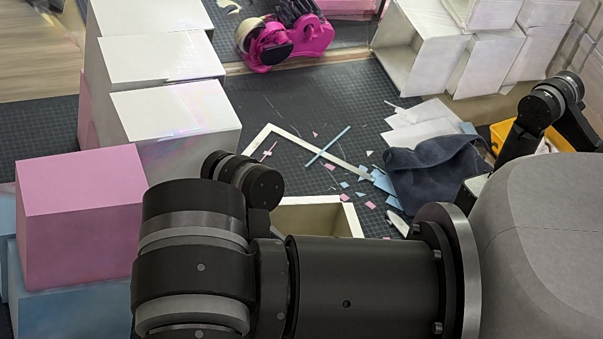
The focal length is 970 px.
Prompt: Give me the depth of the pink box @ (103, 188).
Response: 1.23 m

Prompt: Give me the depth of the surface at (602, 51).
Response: 1.94 m

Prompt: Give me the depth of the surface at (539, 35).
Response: 1.97 m

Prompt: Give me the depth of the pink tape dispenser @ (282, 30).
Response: 1.89 m

